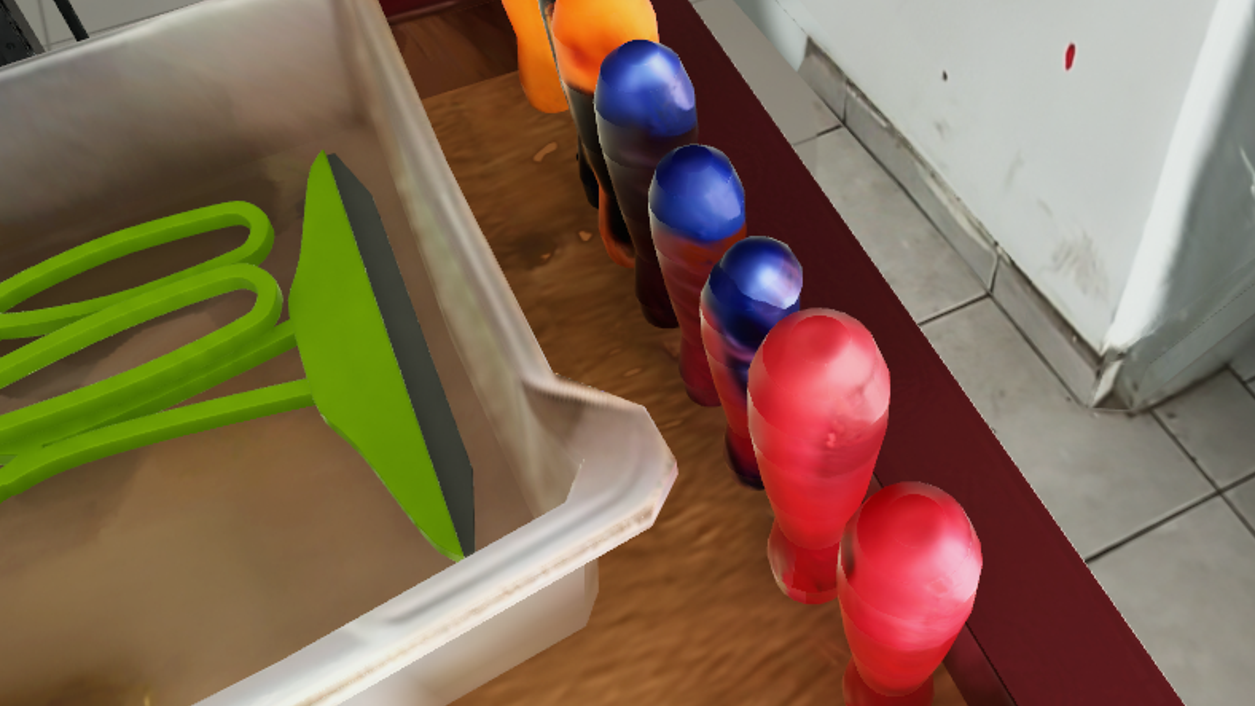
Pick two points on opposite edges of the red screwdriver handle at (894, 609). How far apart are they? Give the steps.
Real span ≈ 2.6 cm
Edge pixels: (837, 597), (963, 625)
Span in the image = sqrt((963 - 837)^2 + (625 - 597)^2) = 129 px
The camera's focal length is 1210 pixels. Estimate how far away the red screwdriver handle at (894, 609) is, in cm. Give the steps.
Distance from the camera = focal length * real span / span in the image = 1210 * 2.6 / 129 = 24.4 cm
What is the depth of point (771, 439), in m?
0.261
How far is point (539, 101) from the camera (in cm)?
44.7
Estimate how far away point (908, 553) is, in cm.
23.2
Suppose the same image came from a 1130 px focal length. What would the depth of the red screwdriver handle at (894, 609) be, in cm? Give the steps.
Distance from the camera = focal length * real span / span in the image = 1130 * 2.6 / 129 = 22.8 cm
